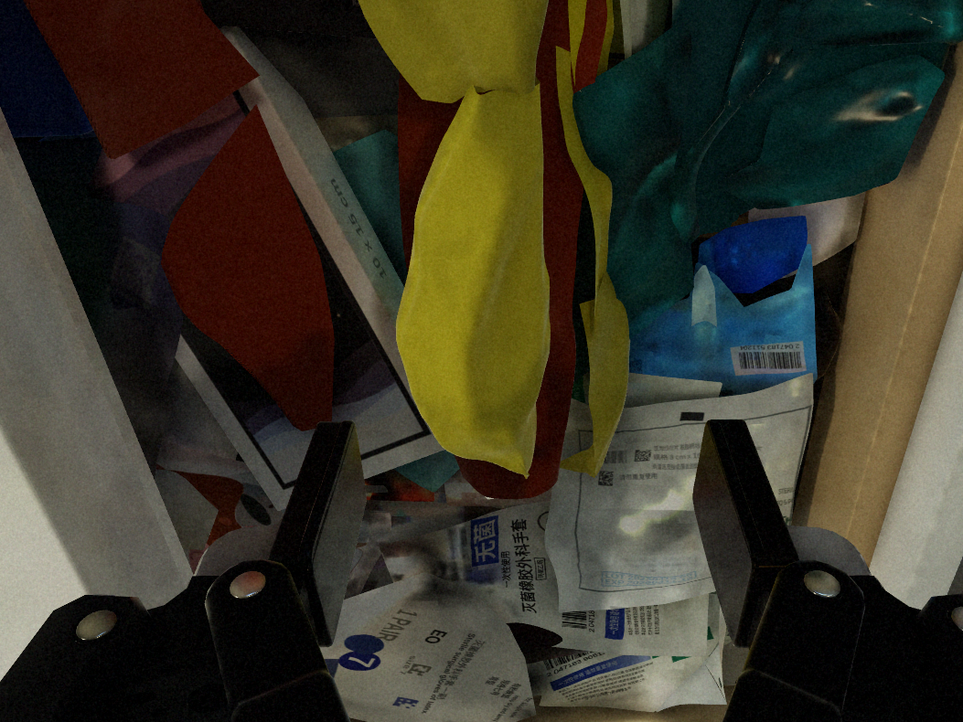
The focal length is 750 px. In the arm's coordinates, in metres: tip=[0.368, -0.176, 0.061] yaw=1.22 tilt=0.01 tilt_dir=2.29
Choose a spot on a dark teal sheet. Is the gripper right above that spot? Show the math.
Dark teal sheet: at (673, 130)
Spot straight below the gripper: (525, 272)
Gap right in the image ≈ 0.049 m
Gap up in the image ≈ 0.030 m
Image right, in the arm's axes = (cos(yaw), sin(yaw)) = (cos(1.22), sin(1.22)) = (0.344, 0.939)
Image up, in the arm's axes = (-sin(yaw), cos(yaw)) = (-0.939, 0.344)
Move = gap right * image right + gap up * image up = 0.049 * (0.344, 0.939) + 0.030 * (-0.939, 0.344) = (-0.011, 0.056) m
New position = tip + move = (0.368, -0.176) + (-0.011, 0.056) = (0.357, -0.120) m
Distance to move = sqrt((-0.011)^2 + 0.056^2) = 0.057 m
Lined up (within 0.02 m)? 0.057 >= 0.02, so no
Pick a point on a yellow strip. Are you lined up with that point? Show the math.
Yellow strip: at (466, 212)
Spot straight below the gripper: (525, 272)
Gap right in the image ≈ -0.016 m
Gap up in the image ≈ 0.025 m
Image right, in the arm's axes = (cos(yaw), sin(yaw)) = (cos(1.22), sin(1.22)) = (0.344, 0.939)
Image up, in the arm's axes = (-sin(yaw), cos(yaw)) = (-0.939, 0.344)
Move = gap right * image right + gap up * image up = -0.016 * (0.344, 0.939) + 0.025 * (-0.939, 0.344) = (-0.029, -0.006) m
New position = tip + move = (0.368, -0.176) + (-0.029, -0.006) = (0.339, -0.182) m
Distance to move = sqrt((-0.029)^2 + (-0.006)^2) = 0.030 m
Lined up (within 0.02 m)? 0.030 >= 0.02, so no
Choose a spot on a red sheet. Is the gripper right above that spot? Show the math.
Red sheet: at (273, 298)
Spot straight below the gripper: (525, 272)
Gap right in the image ≈ -0.088 m
Gap up in the image ≈ -0.025 m
Image right, in the arm's axes = (cos(yaw), sin(yaw)) = (cos(1.22), sin(1.22)) = (0.344, 0.939)
Image up, in the arm's axes = (-sin(yaw), cos(yaw)) = (-0.939, 0.344)
Move = gap right * image right + gap up * image up = -0.088 * (0.344, 0.939) + (-0.025) * (-0.939, 0.344) = (-0.007, -0.091) m
New position = tip + move = (0.368, -0.176) + (-0.007, -0.091) = (0.361, -0.267) m
Distance to move = sqrt((-0.007)^2 + (-0.091)^2) = 0.091 m
Lined up (within 0.02 m)? 0.091 >= 0.02, so no
